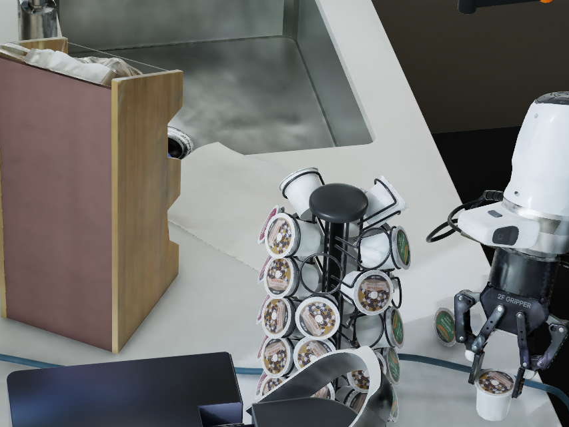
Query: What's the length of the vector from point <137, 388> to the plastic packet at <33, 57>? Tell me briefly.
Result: Looks like 0.50 metres.
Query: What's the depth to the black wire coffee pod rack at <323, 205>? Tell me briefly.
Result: I'd say 2.36 metres.
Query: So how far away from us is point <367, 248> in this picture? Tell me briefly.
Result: About 2.39 metres from the camera.
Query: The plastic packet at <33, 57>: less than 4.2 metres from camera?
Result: Yes
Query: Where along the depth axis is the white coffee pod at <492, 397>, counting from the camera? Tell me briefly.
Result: Its depth is about 2.47 metres.
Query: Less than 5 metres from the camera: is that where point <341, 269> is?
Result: Yes
